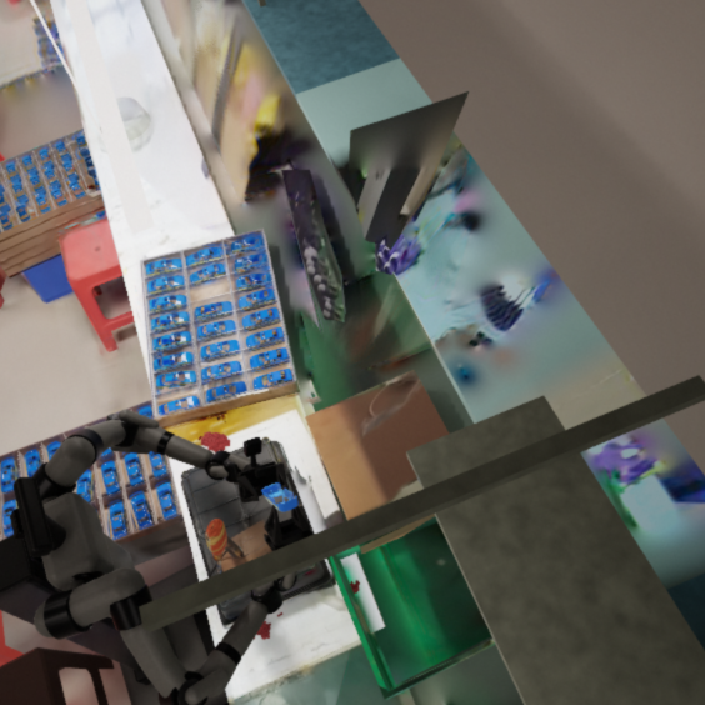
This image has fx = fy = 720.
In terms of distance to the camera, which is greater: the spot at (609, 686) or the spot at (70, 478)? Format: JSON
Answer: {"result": "spot at (70, 478)"}
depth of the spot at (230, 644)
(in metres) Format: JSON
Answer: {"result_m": 1.62}
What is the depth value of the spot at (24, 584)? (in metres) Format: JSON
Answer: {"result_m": 1.55}
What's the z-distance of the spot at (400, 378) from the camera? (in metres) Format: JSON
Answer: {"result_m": 2.15}
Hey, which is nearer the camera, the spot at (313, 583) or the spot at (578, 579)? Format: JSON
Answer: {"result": "spot at (578, 579)"}
